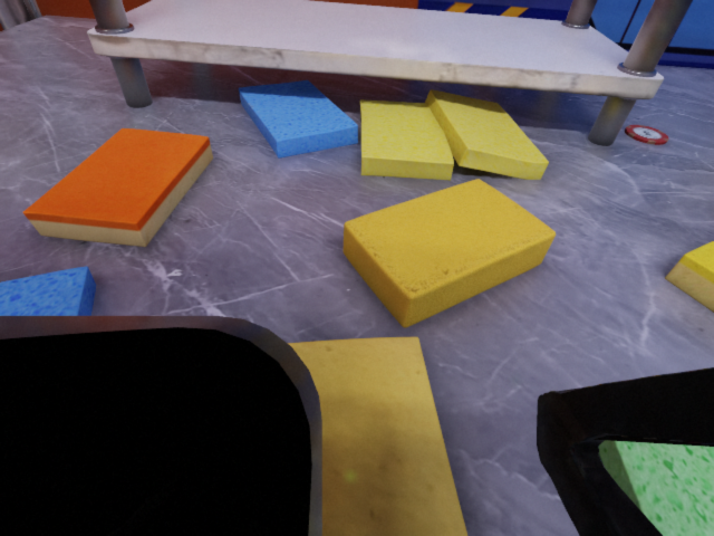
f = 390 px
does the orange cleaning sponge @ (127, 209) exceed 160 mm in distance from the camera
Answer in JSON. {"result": true}
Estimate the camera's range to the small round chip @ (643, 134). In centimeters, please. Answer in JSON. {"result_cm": 39.9}
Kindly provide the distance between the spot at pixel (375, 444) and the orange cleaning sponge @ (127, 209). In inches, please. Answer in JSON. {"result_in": 7.8}
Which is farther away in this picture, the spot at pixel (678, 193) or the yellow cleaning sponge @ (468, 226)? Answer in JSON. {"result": "spot at pixel (678, 193)"}
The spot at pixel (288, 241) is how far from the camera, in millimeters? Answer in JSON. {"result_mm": 253}
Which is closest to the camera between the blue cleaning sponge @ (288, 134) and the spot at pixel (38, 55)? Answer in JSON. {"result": "blue cleaning sponge @ (288, 134)"}
